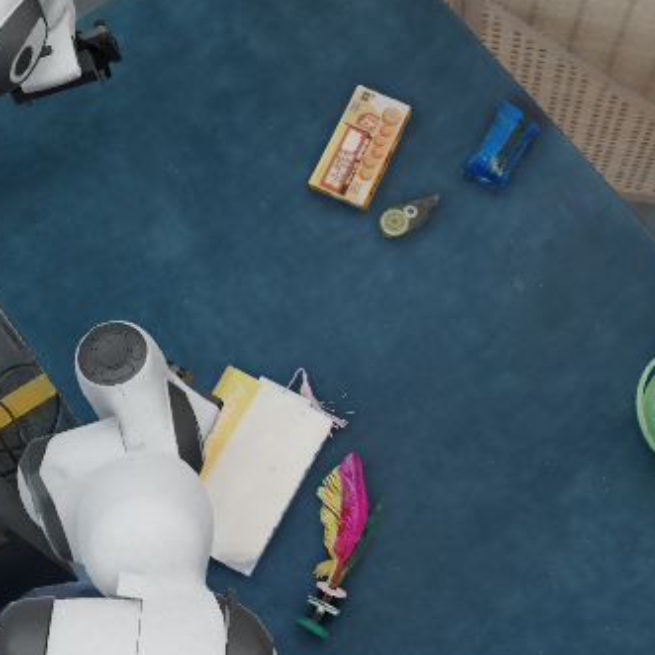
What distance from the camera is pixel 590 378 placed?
1.800 metres

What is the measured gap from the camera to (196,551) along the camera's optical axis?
113.7 centimetres

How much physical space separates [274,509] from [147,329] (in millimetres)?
278

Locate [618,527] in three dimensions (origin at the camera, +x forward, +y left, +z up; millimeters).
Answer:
(1745, -338, -232)

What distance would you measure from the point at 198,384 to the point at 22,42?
537mm

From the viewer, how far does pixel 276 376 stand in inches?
71.40

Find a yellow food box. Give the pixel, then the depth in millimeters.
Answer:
(369, 125), 1886 millimeters

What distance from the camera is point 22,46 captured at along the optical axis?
1.429 m

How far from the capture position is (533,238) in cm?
185.6

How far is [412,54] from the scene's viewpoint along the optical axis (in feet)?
6.363

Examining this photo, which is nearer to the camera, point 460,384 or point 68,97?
point 460,384

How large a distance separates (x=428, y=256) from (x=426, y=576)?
39.5cm

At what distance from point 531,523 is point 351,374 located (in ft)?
0.908

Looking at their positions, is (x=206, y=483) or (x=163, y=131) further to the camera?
(x=163, y=131)

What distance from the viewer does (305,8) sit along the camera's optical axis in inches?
77.36

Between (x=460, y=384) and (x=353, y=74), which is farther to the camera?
(x=353, y=74)

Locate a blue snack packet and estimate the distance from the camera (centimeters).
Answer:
[491, 161], 185.4 centimeters

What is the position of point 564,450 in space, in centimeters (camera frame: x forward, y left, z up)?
(177.5, -28.2, -14.5)

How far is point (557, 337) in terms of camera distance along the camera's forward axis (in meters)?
1.817
